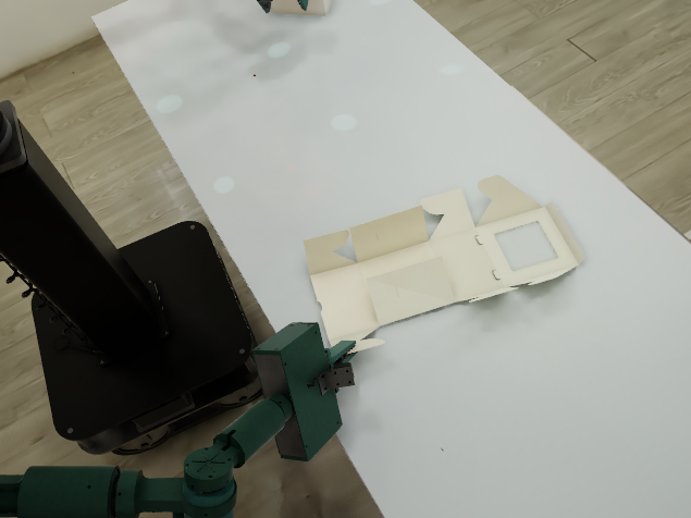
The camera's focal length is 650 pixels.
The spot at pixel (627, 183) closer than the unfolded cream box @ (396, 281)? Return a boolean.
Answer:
False
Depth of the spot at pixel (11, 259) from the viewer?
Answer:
Approx. 1.16 metres
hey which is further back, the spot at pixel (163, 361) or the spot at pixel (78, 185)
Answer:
The spot at pixel (78, 185)
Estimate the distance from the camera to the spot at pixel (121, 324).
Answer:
Approx. 1.43 metres
